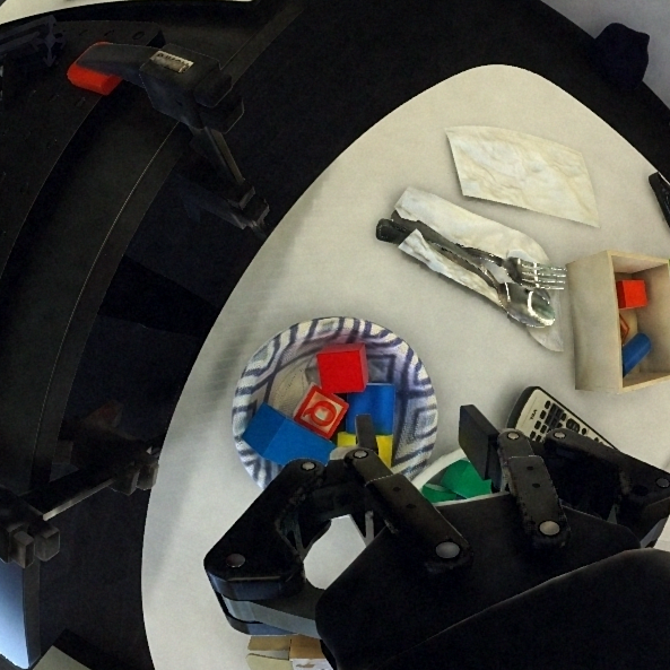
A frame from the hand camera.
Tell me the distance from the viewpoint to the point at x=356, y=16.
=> approximately 44.1 in
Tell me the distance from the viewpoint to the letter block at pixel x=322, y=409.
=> approximately 9.7 in
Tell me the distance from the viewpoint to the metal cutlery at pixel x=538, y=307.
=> approximately 11.4 in
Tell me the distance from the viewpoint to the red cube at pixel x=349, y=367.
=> approximately 9.3 in
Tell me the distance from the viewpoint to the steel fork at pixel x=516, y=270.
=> approximately 11.8 in
